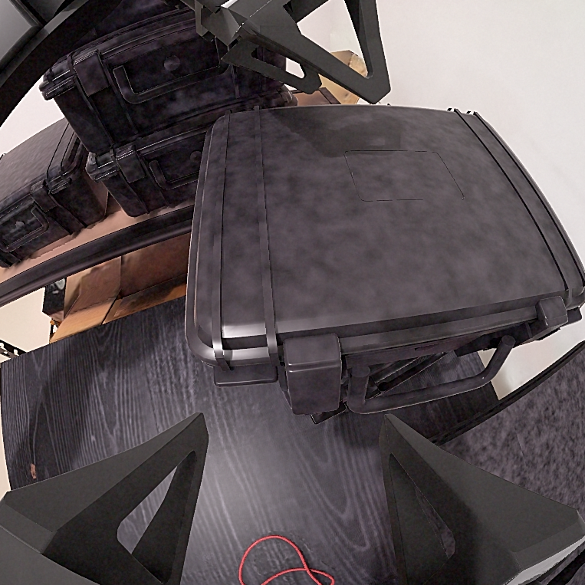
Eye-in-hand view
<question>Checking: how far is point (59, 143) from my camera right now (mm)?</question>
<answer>about 303 millimeters</answer>
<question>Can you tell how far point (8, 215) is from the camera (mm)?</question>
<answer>about 276 millimeters</answer>
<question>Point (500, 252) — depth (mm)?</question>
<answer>about 145 millimeters</answer>
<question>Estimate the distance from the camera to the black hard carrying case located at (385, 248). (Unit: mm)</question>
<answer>about 147 millimeters</answer>
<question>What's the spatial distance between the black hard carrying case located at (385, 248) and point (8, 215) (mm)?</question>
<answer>about 473 millimeters</answer>
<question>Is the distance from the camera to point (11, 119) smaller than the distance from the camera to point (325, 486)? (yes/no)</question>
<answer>no</answer>
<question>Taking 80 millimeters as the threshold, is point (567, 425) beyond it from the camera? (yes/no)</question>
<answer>yes</answer>
